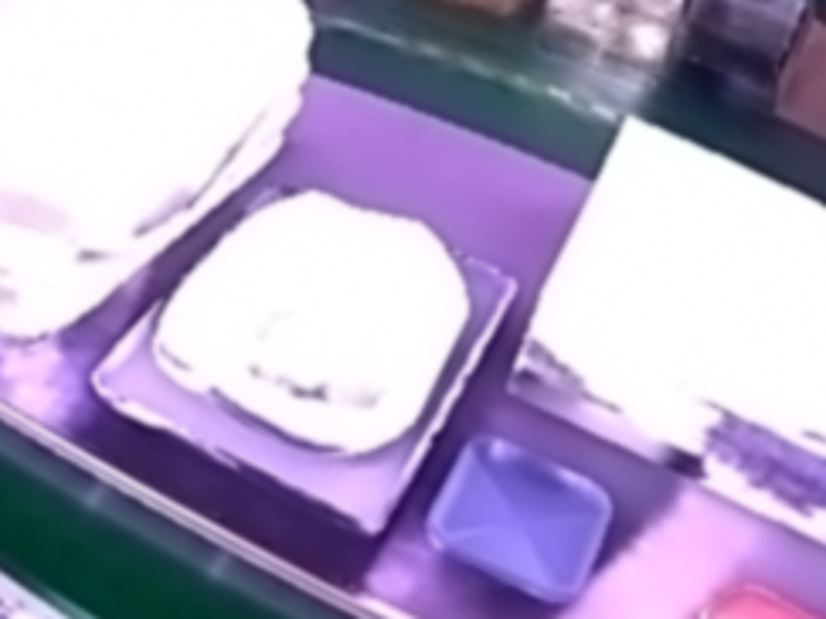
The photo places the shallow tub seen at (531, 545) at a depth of 48.7 cm.
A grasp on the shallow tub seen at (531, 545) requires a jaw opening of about 9.9 cm.
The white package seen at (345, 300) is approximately 16.6 cm in width.
